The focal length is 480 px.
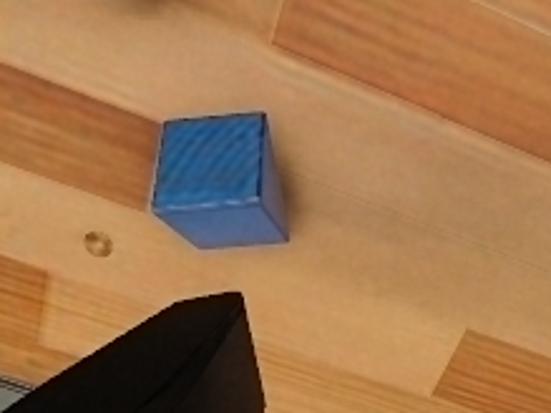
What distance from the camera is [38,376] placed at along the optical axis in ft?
0.634

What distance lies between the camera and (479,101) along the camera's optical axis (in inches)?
4.99

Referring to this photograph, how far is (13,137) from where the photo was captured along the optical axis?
6.49 inches

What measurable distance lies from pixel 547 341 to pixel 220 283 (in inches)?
4.34

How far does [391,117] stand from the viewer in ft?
0.441

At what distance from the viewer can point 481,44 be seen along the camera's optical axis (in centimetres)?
12.3

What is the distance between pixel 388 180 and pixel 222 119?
0.049 m

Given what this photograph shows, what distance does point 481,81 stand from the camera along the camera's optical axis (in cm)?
12.5

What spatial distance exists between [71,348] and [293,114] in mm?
114

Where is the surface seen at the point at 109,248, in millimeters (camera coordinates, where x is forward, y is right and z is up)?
(169, -48, -14)

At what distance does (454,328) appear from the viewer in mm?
149

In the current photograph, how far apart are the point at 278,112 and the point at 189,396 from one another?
0.102m

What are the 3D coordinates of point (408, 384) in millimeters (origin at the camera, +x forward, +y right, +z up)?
(160, 48, -63)

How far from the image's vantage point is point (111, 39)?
0.148m

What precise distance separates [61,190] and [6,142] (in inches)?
0.73

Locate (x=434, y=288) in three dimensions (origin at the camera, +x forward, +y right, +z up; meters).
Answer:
(0.146, 0.052, -0.026)

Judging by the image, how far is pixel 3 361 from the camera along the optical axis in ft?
0.637
